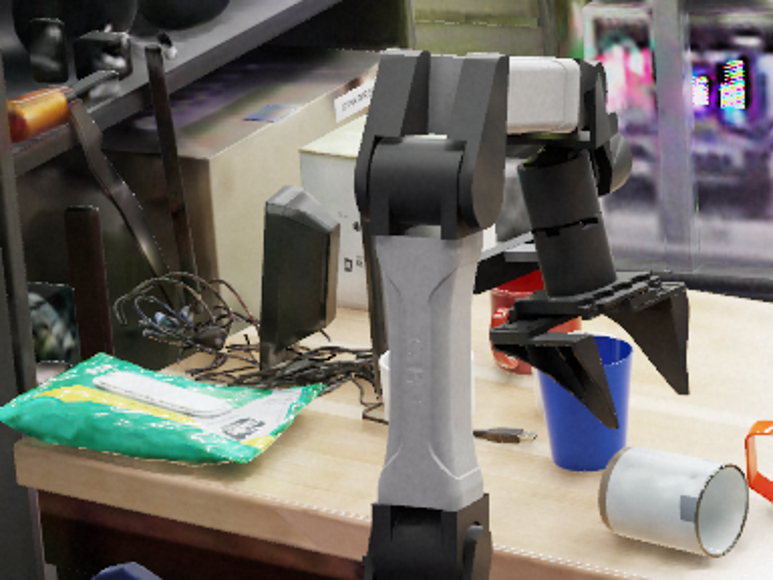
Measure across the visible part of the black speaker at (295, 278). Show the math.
Physical size: about 6.9 cm
Edge pixels: (261, 277), (337, 280)
Size in the image = sqrt((337 - 261)^2 + (280 - 277)^2) = 76 px
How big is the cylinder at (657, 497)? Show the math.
Physical size: about 11.7 cm
Edge pixels: (600, 486), (746, 515)
Size in the image = sqrt((746 - 600)^2 + (515 - 486)^2) = 149 px
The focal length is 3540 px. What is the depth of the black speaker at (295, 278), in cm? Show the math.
Distance from the camera = focal length * physical size / size in the image = 3540 * 6.9 / 76 = 321.4 cm
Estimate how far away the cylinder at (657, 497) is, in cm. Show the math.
Distance from the camera = focal length * physical size / size in the image = 3540 * 11.7 / 149 = 278.0 cm
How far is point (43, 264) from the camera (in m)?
3.951
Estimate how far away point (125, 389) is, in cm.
302.9
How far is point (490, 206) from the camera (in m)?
2.482
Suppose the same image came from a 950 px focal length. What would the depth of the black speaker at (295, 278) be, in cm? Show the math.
Distance from the camera = focal length * physical size / size in the image = 950 * 6.9 / 76 = 86.2 cm
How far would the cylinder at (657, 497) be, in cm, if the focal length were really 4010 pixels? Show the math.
Distance from the camera = focal length * physical size / size in the image = 4010 * 11.7 / 149 = 314.9 cm
